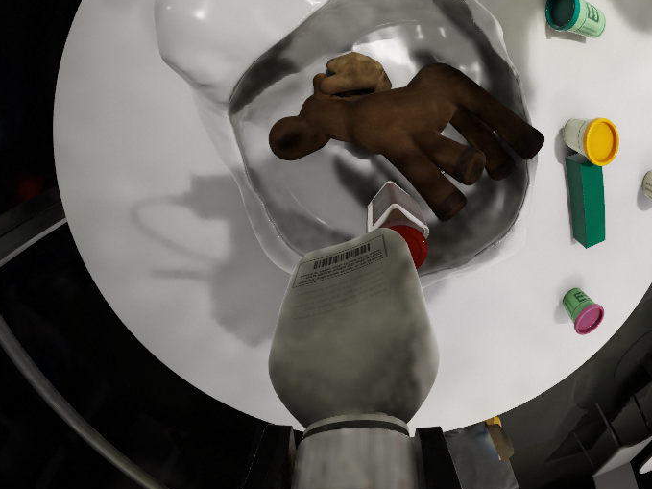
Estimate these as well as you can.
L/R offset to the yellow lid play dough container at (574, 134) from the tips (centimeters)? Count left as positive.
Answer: -23.1
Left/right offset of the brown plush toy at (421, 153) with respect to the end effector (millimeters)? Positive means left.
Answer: -50
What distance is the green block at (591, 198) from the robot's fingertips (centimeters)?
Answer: 36.4
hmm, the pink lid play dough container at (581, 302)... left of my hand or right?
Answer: right
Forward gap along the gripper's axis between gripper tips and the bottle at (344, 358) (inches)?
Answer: 0.4
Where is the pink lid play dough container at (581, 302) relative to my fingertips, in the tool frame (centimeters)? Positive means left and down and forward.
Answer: -30.5, 7.9, 27.0
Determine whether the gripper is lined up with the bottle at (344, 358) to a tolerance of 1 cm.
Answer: no
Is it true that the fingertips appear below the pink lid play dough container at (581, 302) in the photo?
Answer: yes
